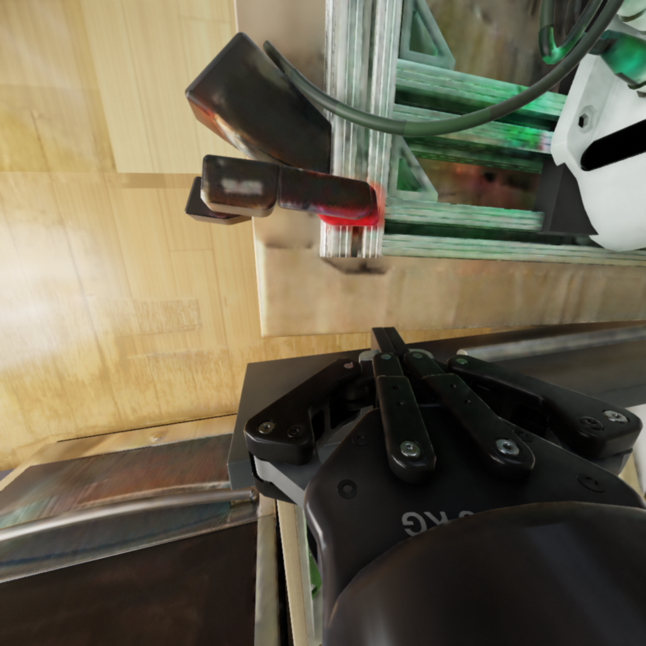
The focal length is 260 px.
[request] depth check: the surface at (225, 200) beyond the surface at (483, 241)? Write 1 for yes and 0 for no.
[reply] 0
[request] Work out how far the surface at (605, 314) is from the camera's viewpoint. Give it in cm.
[reply] Approximately 29.3cm
[request] Estimate the distance between the camera and the surface at (94, 132). Give it in cm.
[reply] Approximately 75.7cm
[request] Estimate depth: the surface at (487, 49). Give it in cm.
[reply] Approximately 19.8cm
